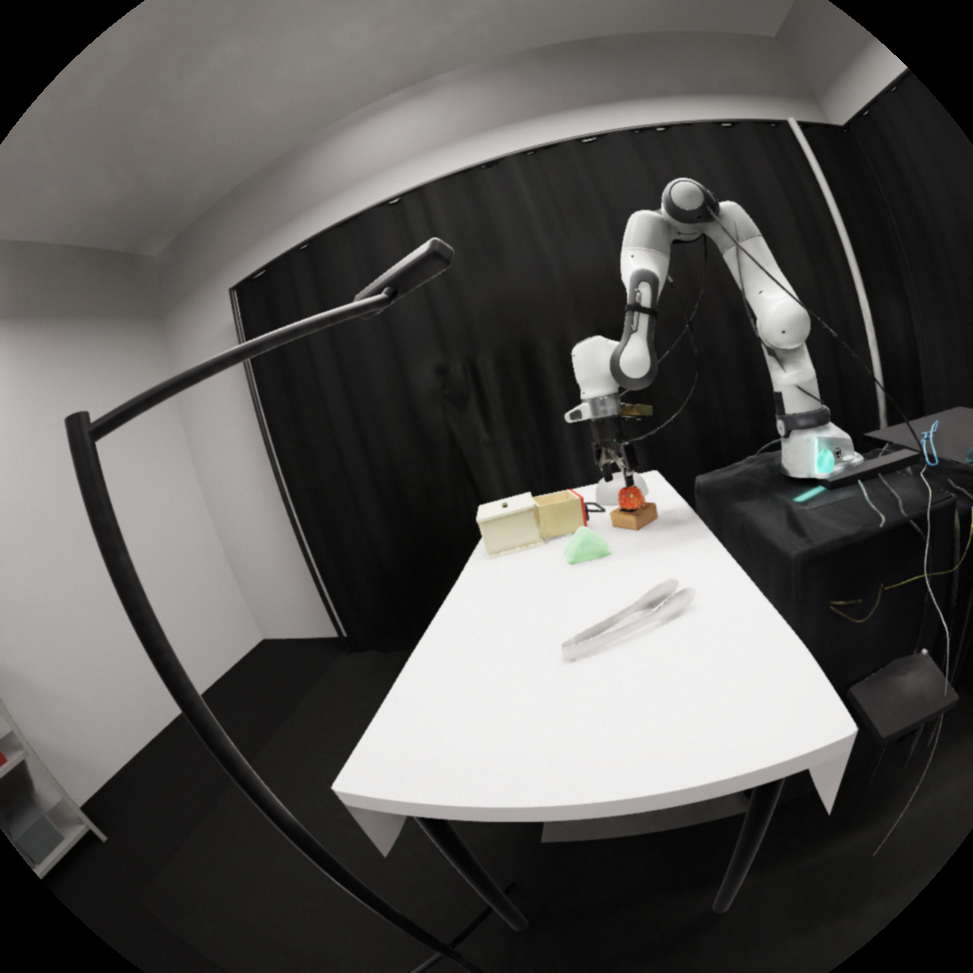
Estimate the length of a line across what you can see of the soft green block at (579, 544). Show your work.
True size ≈ 9.4 cm
Opposite edges: (564, 548), (604, 538)
Apparent size = sqrt((604 - 564)^2 + (548 - 538)^2) = 41 px
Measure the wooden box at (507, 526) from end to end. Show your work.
True size ≈ 13.9 cm
Opposite edges: (481, 533), (534, 519)
Apparent size = sqrt((534 - 481)^2 + (533 - 519)^2) = 55 px
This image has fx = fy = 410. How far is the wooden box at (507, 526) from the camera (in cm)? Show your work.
Distance from the camera = focal length * true size / apparent size = 410 * 13.9 / 55 = 103.6 cm
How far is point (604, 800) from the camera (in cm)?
30.3
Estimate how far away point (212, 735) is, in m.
0.248
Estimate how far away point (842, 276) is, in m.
1.180
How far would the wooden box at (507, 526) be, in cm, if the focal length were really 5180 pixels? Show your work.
Distance from the camera = focal length * true size / apparent size = 5180 * 13.9 / 55 = 1309.1 cm
